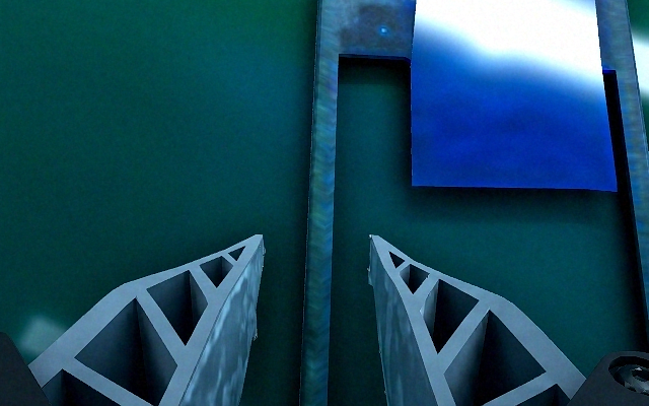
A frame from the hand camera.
What's the vertical misalignment between the gripper heading and point (264, 59), seen in the wrist cam (centimeters)? -> 3.8 up
Sideways distance, fingertips to point (550, 230) (centimeters)? -> 5.3 to the right
how far ahead along the gripper direction is point (550, 230)
Give it in centimeters. Digits only. -> 1.1
Would you say point (561, 269) is less than 10 cm from the gripper's fingertips? -> Yes
How far vertically does point (550, 230) sit from the gripper's forward line, in the gripper's own frame (centimeters)? -> 0.4 up
How far does the hand need to go straight ahead to be even with point (264, 59) (centimeters)? Digits only. -> 3.8
